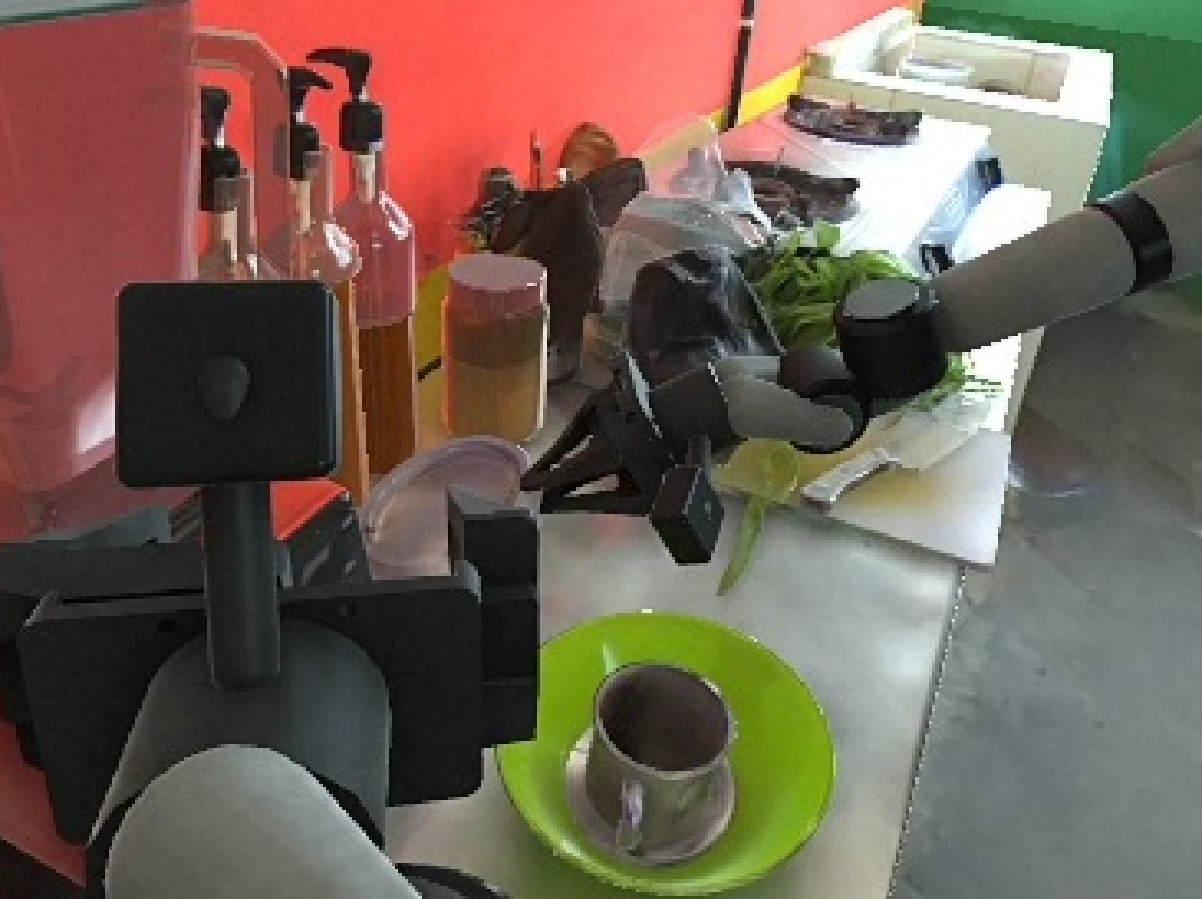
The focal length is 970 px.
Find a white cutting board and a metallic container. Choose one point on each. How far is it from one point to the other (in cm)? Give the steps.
White cutting board: at (930, 508), depth: about 78.2 cm
Metallic container: at (663, 785), depth: about 47.7 cm
Offset across the image: about 24.1 cm
Depth offset = 78.2 - 47.7 = 30.5 cm
Distance = sqrt(offset across the image^2 + depth offset^2) = sqrt(24.1^2 + 30.5^2) = 38.9 cm
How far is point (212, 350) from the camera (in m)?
0.19
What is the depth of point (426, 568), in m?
0.59
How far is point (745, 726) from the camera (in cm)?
55.8
